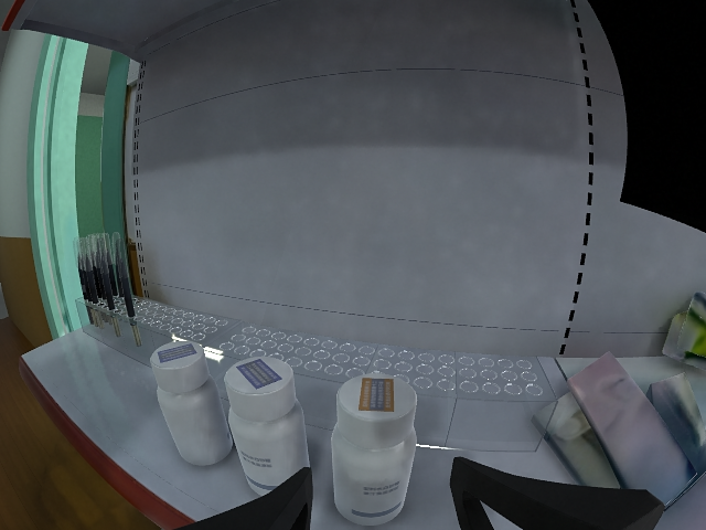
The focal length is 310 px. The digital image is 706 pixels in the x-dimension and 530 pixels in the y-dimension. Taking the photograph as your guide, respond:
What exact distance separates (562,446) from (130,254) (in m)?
0.88

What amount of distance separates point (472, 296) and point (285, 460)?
0.884ft

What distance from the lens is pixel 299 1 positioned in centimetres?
30.2

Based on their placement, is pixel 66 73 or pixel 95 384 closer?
pixel 95 384

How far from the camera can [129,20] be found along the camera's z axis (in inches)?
10.92

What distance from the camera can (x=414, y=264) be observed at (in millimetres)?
347

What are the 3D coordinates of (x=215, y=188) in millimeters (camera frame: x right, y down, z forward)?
(-197, -110, 399)

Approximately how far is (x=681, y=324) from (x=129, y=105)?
1154 mm

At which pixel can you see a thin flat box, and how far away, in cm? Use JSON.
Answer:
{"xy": [617, 402], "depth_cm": 17.8}

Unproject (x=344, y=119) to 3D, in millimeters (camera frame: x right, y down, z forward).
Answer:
(-10, -169, 329)

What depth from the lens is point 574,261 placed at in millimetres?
291

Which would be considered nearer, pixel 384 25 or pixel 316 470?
pixel 316 470

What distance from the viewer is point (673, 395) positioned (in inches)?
6.44

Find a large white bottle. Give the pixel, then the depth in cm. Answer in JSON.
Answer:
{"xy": [269, 395], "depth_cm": 14.0}

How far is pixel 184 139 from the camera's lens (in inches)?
15.63

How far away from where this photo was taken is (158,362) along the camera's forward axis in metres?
0.16

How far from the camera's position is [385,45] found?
29.4 centimetres

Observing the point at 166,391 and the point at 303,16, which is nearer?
the point at 166,391

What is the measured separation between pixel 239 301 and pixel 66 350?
0.29 meters
